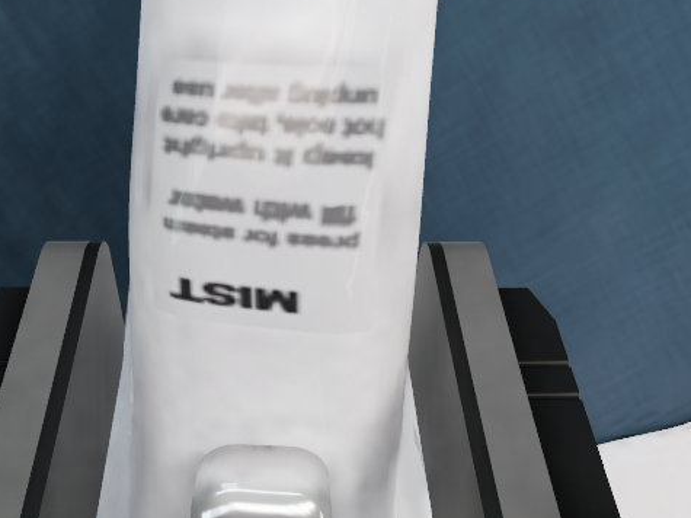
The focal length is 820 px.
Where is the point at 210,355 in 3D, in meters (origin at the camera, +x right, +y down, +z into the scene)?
(-0.014, 0.009, 0.081)

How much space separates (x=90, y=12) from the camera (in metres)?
0.196

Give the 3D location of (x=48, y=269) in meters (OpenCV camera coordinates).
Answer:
(-0.034, 0.001, 0.090)

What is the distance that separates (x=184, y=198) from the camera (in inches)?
2.85

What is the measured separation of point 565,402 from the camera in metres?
0.088

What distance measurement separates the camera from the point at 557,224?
0.224 meters

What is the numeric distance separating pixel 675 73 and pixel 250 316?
0.169 meters

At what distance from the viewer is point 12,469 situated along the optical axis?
73 millimetres

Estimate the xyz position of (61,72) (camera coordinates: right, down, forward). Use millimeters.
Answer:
(-73, -48, 201)

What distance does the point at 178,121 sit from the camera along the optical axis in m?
0.070

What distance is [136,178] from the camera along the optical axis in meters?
0.076

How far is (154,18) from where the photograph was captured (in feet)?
0.228

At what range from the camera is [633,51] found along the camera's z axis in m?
0.208
